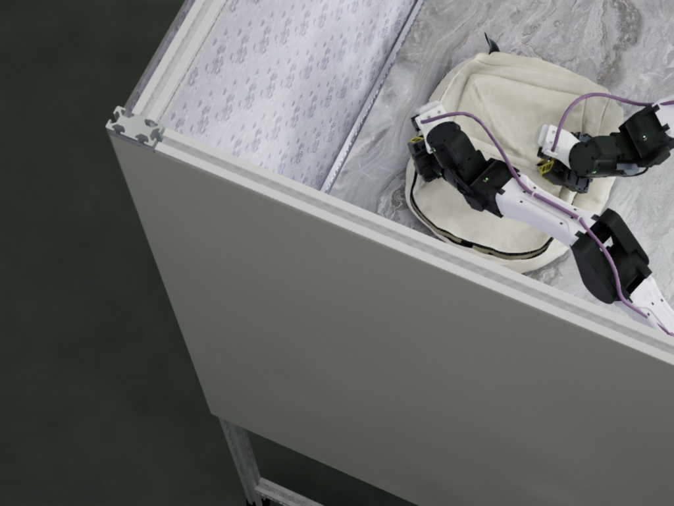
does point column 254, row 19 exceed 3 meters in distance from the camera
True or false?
False.

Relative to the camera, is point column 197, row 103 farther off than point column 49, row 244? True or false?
False.

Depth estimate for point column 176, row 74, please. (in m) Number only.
1.76

